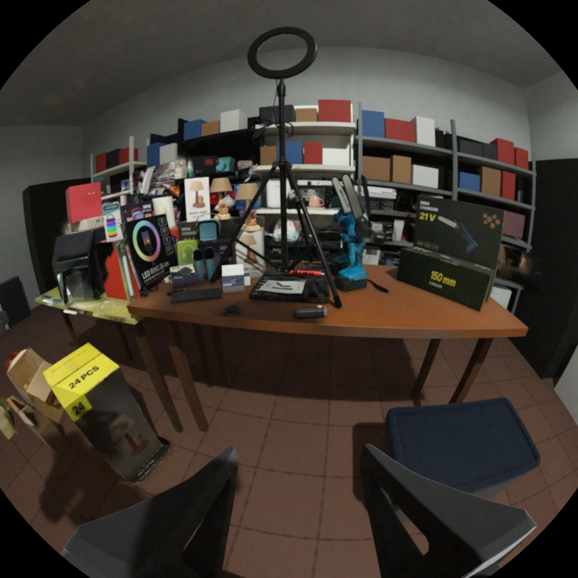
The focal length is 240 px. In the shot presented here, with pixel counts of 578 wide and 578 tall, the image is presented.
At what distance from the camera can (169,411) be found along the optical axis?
3.331 ft

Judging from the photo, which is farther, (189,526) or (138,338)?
(138,338)

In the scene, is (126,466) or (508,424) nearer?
(508,424)

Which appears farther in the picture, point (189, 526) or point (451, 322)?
point (451, 322)

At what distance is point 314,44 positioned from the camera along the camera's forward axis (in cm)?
52.9

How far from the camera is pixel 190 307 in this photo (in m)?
0.686

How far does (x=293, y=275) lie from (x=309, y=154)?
1.320 m

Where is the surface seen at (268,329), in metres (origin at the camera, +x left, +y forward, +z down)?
(0.056, 0.632, 0.108)

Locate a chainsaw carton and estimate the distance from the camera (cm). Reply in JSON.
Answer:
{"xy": [456, 225], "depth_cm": 73.8}

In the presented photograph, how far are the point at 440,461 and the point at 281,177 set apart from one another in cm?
111.3

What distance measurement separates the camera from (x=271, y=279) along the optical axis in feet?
2.835

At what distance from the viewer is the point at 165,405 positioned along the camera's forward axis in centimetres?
100.3

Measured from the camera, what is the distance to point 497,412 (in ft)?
2.201

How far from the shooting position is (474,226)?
2.226 feet

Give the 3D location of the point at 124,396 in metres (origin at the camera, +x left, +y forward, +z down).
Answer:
(0.702, 0.796, 0.458)

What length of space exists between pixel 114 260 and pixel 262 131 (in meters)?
0.760

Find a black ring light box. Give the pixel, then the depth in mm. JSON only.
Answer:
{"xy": [140, 239], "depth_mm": 758}

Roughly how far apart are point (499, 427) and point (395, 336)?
725mm

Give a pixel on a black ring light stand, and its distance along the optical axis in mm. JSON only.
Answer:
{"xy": [279, 75], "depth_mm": 603}

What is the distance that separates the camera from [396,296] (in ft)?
2.489

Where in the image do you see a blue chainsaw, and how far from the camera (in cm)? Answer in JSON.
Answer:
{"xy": [344, 282], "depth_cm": 78.6}
